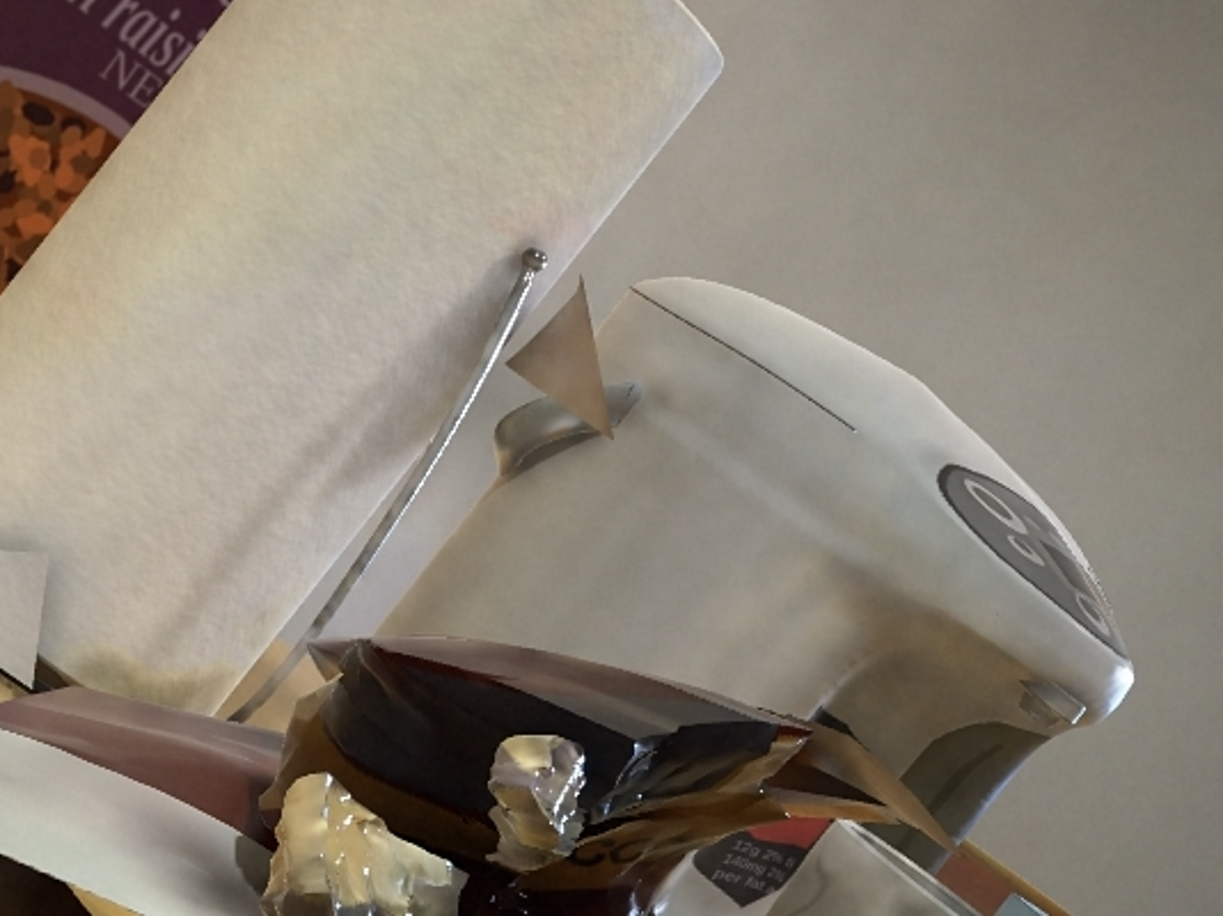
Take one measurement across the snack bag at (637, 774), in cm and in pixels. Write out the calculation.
True span ≈ 14.7 cm
Edges: (277, 774), (890, 774)
Apparent span = 890 - 277 = 613 px
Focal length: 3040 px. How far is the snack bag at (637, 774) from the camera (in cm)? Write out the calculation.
Depth = focal length × true span / apparent span = 3040 × 14.7 / 613 = 72.9 cm
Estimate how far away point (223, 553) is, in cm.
93.2
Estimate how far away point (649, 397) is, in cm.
121.1
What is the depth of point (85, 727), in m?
0.80
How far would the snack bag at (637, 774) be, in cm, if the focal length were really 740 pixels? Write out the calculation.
Depth = focal length × true span / apparent span = 740 × 14.7 / 613 = 17.7 cm
